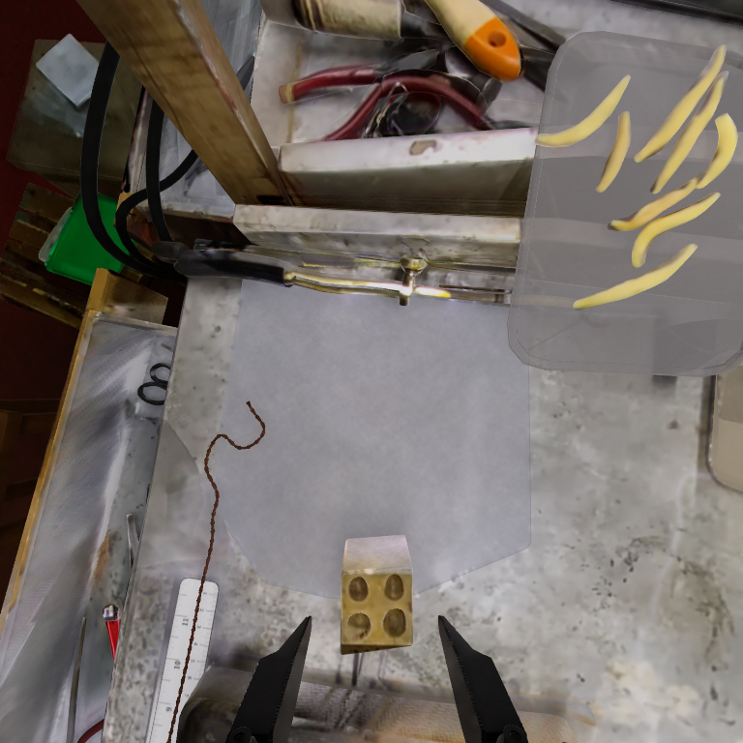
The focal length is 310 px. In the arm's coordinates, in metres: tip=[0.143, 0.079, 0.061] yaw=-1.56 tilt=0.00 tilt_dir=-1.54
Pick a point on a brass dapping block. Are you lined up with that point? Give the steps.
Brass dapping block: at (374, 618)
Where the gripper would land: (374, 605)
Error right in the image ≈ 0.000 m
Error up in the image ≈ -0.006 m
Image right, in the arm's axes = (cos(yaw), sin(yaw)) = (cos(-1.56), sin(-1.56)) = (0.011, -1.000)
Image up, in the arm's axes = (-sin(yaw), cos(yaw)) = (1.000, 0.011)
Move = error right × image right + error up × image up = 0.000 × (0.011, -1.000) + (-0.006) × (1.000, 0.011) = (-0.006, 0.000) m
Target = tip + move = (0.143, 0.079) + (-0.006, 0.000) = (0.137, 0.079) m
Length of the move = √((-0.006)² + 0.000²) = 0.006 m
Lined up (within 0.02 m)? 0.006 < 0.02, so yes
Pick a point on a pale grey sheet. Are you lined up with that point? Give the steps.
Pale grey sheet: at (452, 471)
Where the gripper would land: (374, 605)
Error right in the image ≈ 0.052 m
Error up in the image ≈ 0.059 m
Image right, in the arm's axes = (cos(yaw), sin(yaw)) = (cos(-1.56), sin(-1.56)) = (0.011, -1.000)
Image up, in the arm's axes = (-sin(yaw), cos(yaw)) = (1.000, 0.011)
Move = error right × image right + error up × image up = 0.052 × (0.011, -1.000) + 0.059 × (1.000, 0.011) = (0.060, -0.051) m
Target = tip + move = (0.143, 0.079) + (0.060, -0.051) = (0.203, 0.028) m
Length of the move = √(0.060² + (-0.051)²) = 0.079 m
Lined up (within 0.02 m)? 0.079 ≥ 0.02, so no
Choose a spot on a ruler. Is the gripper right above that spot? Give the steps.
Ruler: at (171, 667)
Where the gripper would land: (374, 605)
Error right in the image ≈ -0.126 m
Error up in the image ≈ -0.058 m
Image right, in the arm's axes = (cos(yaw), sin(yaw)) = (cos(-1.56), sin(-1.56)) = (0.011, -1.000)
Image up, in the arm's axes = (-sin(yaw), cos(yaw)) = (1.000, 0.011)
Move = error right × image right + error up × image up = -0.126 × (0.011, -1.000) + (-0.058) × (1.000, 0.011) = (-0.059, 0.125) m
Target = tip + move = (0.143, 0.079) + (-0.059, 0.125) = (0.084, 0.204) m
Length of the move = √((-0.059)² + 0.125²) = 0.138 m
Lined up (within 0.02 m)? 0.138 ≥ 0.02, so no
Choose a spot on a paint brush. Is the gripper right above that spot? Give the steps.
Paint brush: at (460, 23)
Where the gripper would land: (374, 605)
Error right in the image ≈ 0.057 m
Error up in the image ≈ 0.344 m
Image right, in the arm's axes = (cos(yaw), sin(yaw)) = (cos(-1.56), sin(-1.56)) = (0.011, -1.000)
Image up, in the arm's axes = (-sin(yaw), cos(yaw)) = (1.000, 0.011)
Move = error right × image right + error up × image up = 0.057 × (0.011, -1.000) + 0.344 × (1.000, 0.011) = (0.345, -0.053) m
Target = tip + move = (0.143, 0.079) + (0.345, -0.053) = (0.488, 0.026) m
Length of the move = √(0.345² + (-0.053)²) = 0.349 m
Lined up (within 0.02 m)? 0.349 ≥ 0.02, so no
